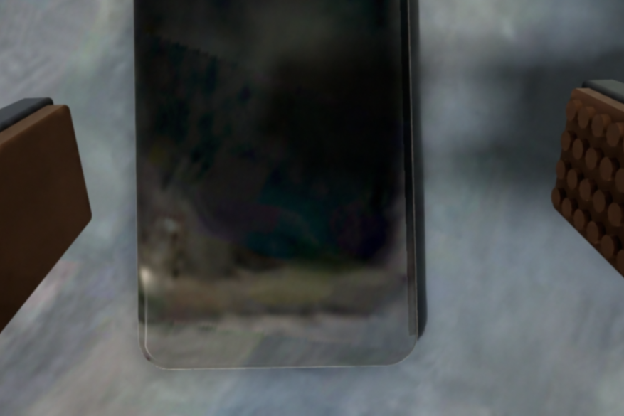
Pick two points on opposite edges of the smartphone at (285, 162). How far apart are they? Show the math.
True span ≈ 7.7 cm
Endpoints: (135, 165), (413, 161)
Span in pixels = √((413 − 135)² + (165 − 161)²) = 278 px
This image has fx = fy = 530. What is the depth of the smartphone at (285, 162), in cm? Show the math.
Depth = focal length × true span ÷ span in pixels = 530 × 7.7 ÷ 278 = 14.7 cm
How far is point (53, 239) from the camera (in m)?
0.08
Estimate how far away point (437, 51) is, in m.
0.16
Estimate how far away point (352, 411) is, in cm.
15.5
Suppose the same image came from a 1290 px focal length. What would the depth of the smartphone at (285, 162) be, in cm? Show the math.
Depth = focal length × true span ÷ span in pixels = 1290 × 7.7 ÷ 278 = 35.7 cm
